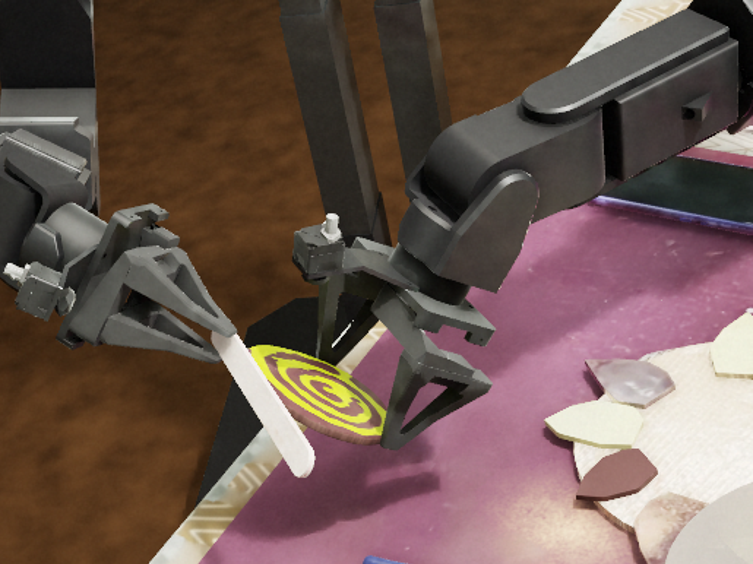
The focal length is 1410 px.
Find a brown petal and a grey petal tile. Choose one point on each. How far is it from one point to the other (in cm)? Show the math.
Brown petal: at (606, 482), depth ~ 95.7 cm
Grey petal tile: at (639, 379), depth ~ 102.7 cm
Difference in the image plane ~ 8.0 cm
Depth difference = 102.7 - 95.7 = 7.0 cm
Straight-line distance = sqrt(difference in the image plane**2 + depth difference**2) = sqrt(8.0**2 + 7.0**2) = 10.6 cm
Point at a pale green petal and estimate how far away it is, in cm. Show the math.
Location: (625, 425)
Edges: (551, 415), (640, 431)
Span in pixels = sqrt((640 - 551)**2 + (431 - 415)**2) = 90 px
True span ~ 6.5 cm
Depth = focal length * true span / span in pixels = 1410 * 6.5 / 90 = 101.8 cm
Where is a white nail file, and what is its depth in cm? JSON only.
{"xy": [239, 352], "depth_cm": 93.4}
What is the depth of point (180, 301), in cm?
93.0
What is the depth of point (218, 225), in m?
2.693
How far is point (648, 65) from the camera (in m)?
0.903
